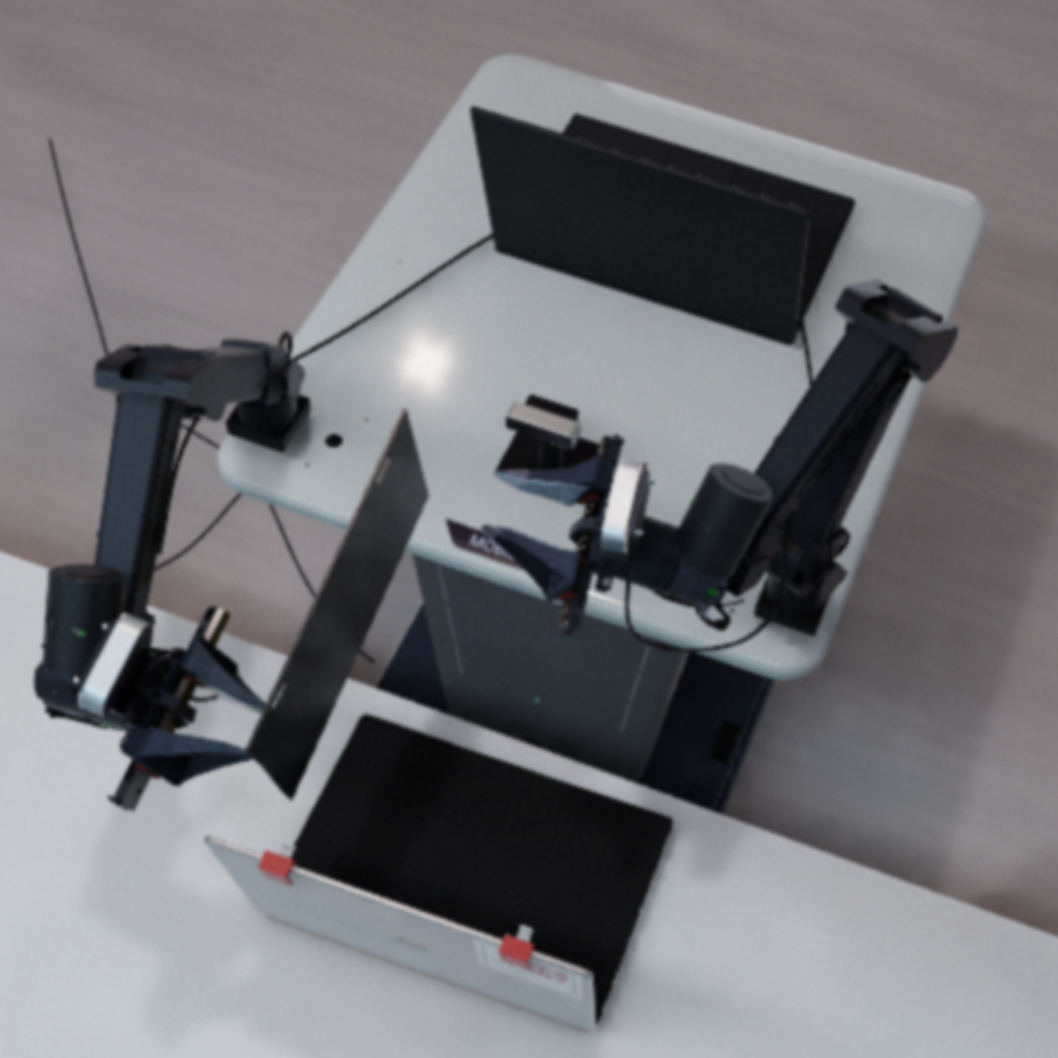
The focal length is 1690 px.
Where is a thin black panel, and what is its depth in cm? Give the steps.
Location: (319, 640)
Endpoints: (268, 775), (416, 446)
Apparent span = √((416 − 268)² + (775 − 446)²) = 361 px
Actual span ≈ 29.9 cm
Depth = focal length × actual span / apparent span = 1690 × 29.9 / 361 = 140.0 cm
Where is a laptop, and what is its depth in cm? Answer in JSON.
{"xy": [491, 838], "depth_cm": 158.7}
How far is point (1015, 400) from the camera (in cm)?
298.7
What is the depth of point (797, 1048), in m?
1.516
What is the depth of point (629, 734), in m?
2.229
